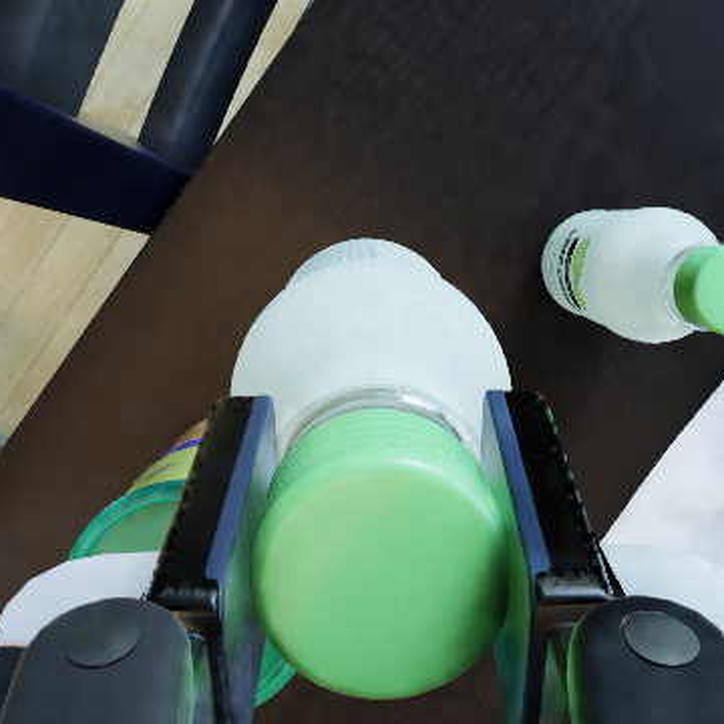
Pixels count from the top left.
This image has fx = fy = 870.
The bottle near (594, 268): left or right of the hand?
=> right
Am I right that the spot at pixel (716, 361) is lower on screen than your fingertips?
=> no
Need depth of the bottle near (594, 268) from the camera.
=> 31.1cm
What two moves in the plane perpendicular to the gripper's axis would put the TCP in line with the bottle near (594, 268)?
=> 7.7cm to the right / 4.6cm down
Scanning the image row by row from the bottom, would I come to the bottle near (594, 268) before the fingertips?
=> no
